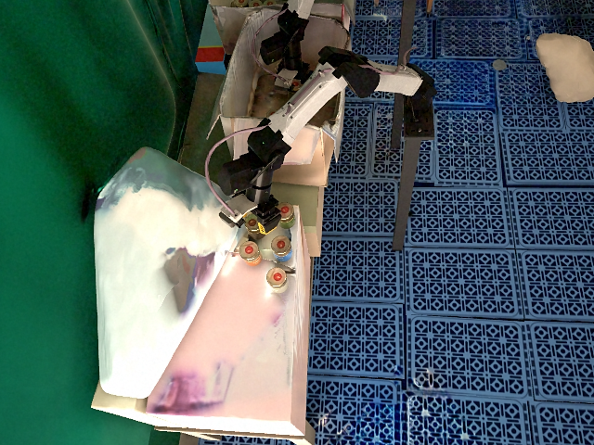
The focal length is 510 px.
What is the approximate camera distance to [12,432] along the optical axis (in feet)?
3.126

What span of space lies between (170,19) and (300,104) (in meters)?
0.839

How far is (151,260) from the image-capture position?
44.03 inches

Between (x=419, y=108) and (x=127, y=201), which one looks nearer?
(x=127, y=201)

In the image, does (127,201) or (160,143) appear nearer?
(127,201)

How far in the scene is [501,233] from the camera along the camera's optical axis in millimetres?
2218

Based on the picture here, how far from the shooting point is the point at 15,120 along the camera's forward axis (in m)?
0.867

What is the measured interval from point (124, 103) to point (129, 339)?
1.794 feet

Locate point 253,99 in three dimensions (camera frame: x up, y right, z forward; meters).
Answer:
(0.422, -0.148, 1.742)

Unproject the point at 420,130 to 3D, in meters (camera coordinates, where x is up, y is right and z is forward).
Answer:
(0.247, 0.331, 1.355)

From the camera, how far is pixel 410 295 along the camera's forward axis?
2.136 metres

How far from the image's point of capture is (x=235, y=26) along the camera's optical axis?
5.412ft

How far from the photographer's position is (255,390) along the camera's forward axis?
117.1 centimetres

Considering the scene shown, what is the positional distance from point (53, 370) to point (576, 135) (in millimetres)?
2381

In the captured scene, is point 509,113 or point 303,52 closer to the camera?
point 303,52

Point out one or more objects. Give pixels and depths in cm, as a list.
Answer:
- lidded container (279, 284): 120.6 cm

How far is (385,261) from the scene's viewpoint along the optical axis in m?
2.216

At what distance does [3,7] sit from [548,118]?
2368 mm
